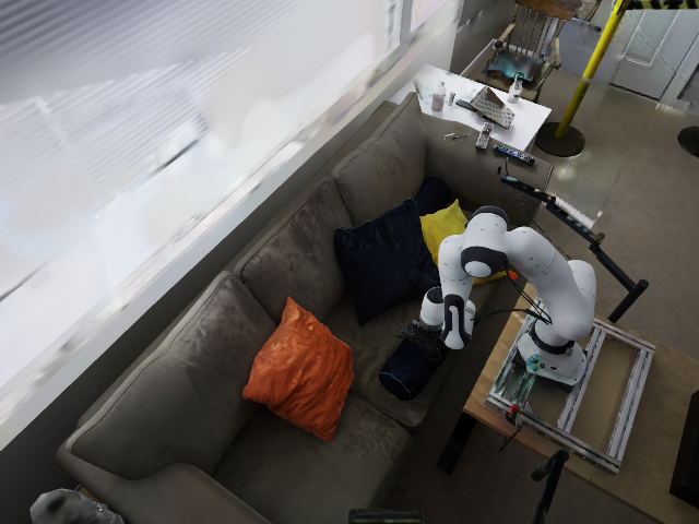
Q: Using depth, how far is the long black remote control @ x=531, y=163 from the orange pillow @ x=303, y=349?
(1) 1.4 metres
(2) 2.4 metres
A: 1
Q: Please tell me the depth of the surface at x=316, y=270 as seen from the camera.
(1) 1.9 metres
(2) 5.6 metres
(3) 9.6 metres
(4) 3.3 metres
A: 1
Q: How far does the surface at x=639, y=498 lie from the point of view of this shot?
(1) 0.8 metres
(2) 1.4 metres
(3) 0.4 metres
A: 2
